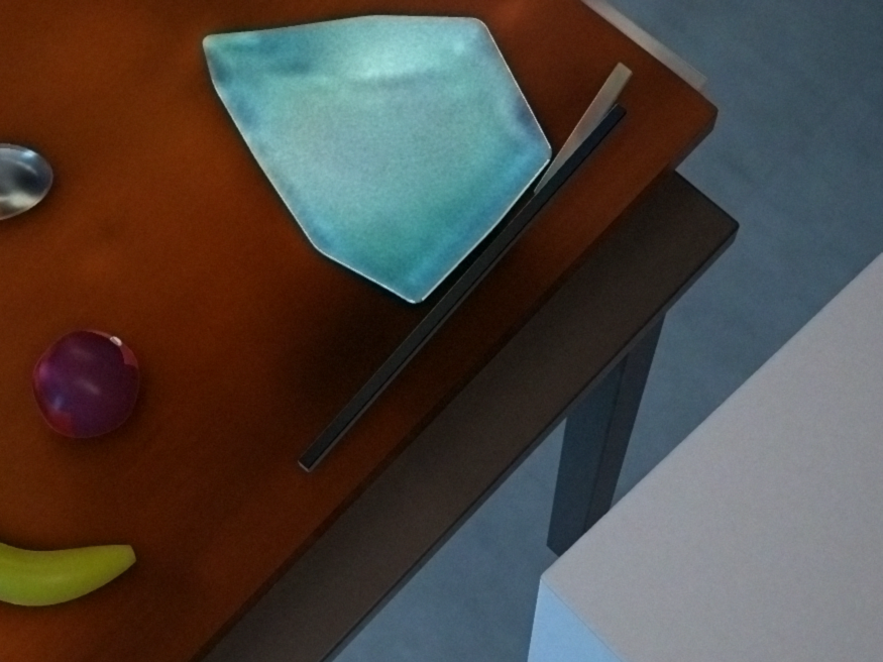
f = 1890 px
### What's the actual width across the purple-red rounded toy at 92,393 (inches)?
1.7 inches.

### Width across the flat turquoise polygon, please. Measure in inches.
4.5 inches.

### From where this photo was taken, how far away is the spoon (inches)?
32.3 inches.

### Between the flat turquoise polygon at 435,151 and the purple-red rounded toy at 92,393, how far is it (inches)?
7.2 inches.

